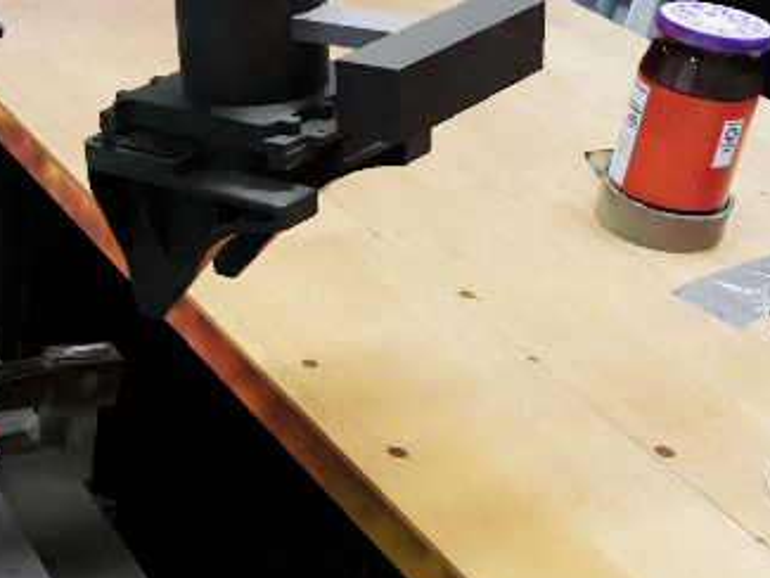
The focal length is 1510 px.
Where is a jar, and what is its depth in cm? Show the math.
Location: (690, 95)
Opposite edges: (661, 213), (708, 50)
Apparent span = √((708 − 661)² + (213 − 50)²) = 170 px
Real span ≈ 9.8 cm
Distance from the camera = focal length × real span / apparent span = 1510 × 9.8 / 170 = 87.0 cm
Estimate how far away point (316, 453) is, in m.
0.707
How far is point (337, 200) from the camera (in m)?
0.923
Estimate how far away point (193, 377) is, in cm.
154.5
